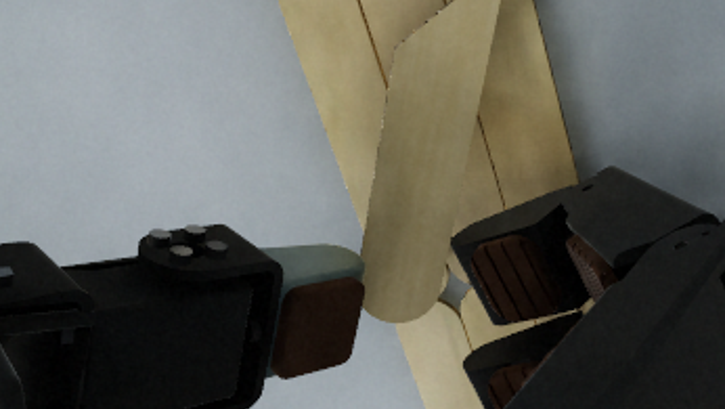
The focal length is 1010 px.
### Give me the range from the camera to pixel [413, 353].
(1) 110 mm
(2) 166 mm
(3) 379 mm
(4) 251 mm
4

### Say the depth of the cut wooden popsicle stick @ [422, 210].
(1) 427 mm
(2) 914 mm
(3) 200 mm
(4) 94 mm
3

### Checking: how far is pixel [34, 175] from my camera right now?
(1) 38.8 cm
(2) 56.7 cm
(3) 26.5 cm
3

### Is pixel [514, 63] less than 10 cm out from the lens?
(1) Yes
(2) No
2

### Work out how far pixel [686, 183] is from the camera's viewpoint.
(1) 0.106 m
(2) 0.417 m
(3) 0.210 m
3

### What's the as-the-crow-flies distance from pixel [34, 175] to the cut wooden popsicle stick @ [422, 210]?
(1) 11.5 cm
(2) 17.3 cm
1

